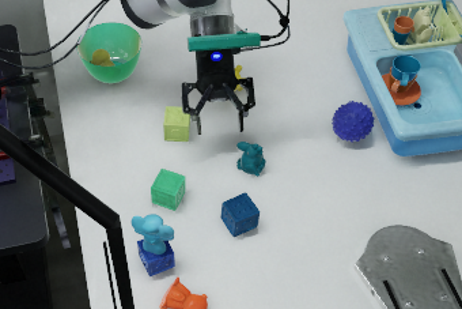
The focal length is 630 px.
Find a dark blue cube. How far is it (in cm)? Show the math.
Location: (233, 215)
Endpoints: (232, 198), (248, 231)
Apparent size = sqrt((248 - 232)^2 + (231 - 198)^2) = 37 px
Real size: about 7.5 cm
Depth = focal length * real size / apparent size = 630 * 7.5 / 37 = 127.7 cm
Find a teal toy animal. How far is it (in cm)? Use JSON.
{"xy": [253, 151], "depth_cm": 129.1}
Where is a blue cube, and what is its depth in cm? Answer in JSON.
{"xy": [162, 264], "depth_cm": 118.9}
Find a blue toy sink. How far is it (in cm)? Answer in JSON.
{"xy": [458, 94], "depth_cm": 136.8}
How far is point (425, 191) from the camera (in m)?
1.293
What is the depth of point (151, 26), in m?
1.235
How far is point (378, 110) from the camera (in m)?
1.383
